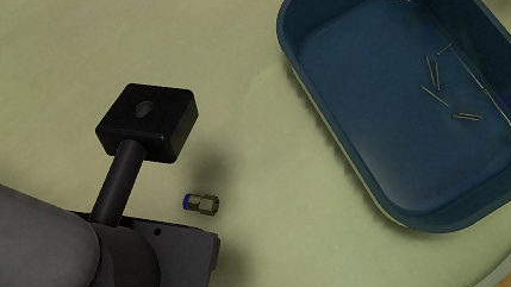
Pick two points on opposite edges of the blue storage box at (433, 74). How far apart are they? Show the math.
True size ≈ 16.8 cm
Edges: (333, 137), (506, 29)
Apparent size = √((506 − 333)² + (137 − 29)²) = 204 px
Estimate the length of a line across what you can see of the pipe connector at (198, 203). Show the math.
True size ≈ 3.2 cm
Edges: (183, 201), (219, 207)
Apparent size = √((219 − 183)² + (207 − 201)²) = 36 px
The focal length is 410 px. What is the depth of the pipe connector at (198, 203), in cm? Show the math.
Distance = focal length × true size ÷ apparent size = 410 × 3.2 ÷ 36 = 36.4 cm
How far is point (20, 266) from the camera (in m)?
0.140
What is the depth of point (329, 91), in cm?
39.6
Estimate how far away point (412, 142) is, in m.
0.375
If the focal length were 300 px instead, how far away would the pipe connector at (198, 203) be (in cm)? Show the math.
Distance = focal length × true size ÷ apparent size = 300 × 3.2 ÷ 36 = 26.7 cm
